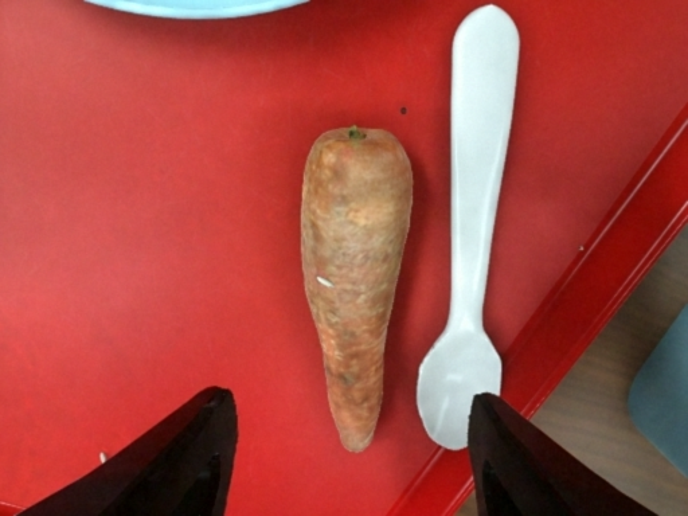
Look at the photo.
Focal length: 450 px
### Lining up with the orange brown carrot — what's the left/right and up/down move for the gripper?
Right: 0.001 m / up: 0.006 m.

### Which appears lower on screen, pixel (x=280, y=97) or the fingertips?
The fingertips.

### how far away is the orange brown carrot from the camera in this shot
Approx. 0.133 m.

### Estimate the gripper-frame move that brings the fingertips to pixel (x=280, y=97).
Left: 0.023 m / up: 0.056 m / forward: 0.077 m.

